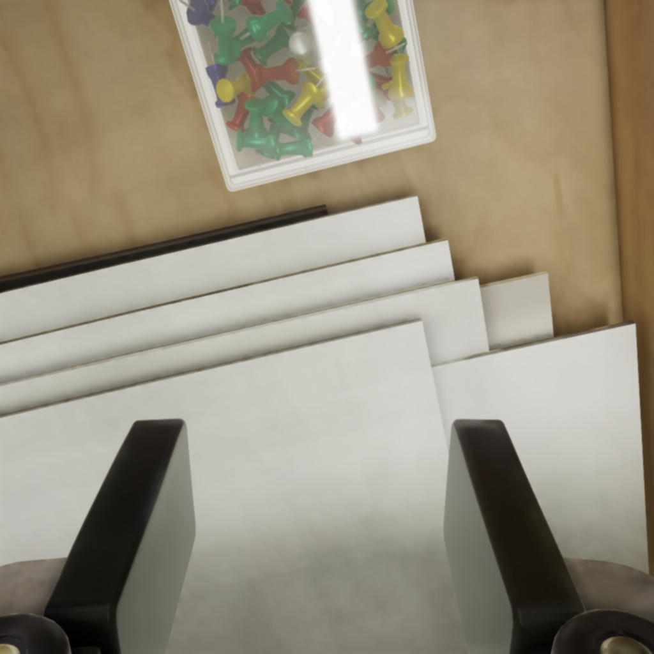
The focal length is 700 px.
**Tell which is farther away: the spot at 649,630 or the spot at 182,498.**
The spot at 182,498

**Tell me how far into the scene the spot at 389,400 sits, measured from the camera. (in m) A rough figure will do.**
0.26 m

**Tell me the distance between the camera and the spot at 600,513. (in m) A rough figure will do.**
0.28 m

**Estimate, in the real 3D scene, the distance from the spot at 578,226 to the spot at 182,498. (in m) A rough figure will do.**
0.21 m

**Could you estimate how far the spot at 262,299 is from the camera? (in m) A rough figure will do.**
0.25 m

**Depth reading at the spot at 578,226? (in m) A rough figure will do.**
0.26 m

**Give the 3D distance separating the spot at 446,472 and the spot at 389,400. (in m) A rough figure will do.**
0.04 m

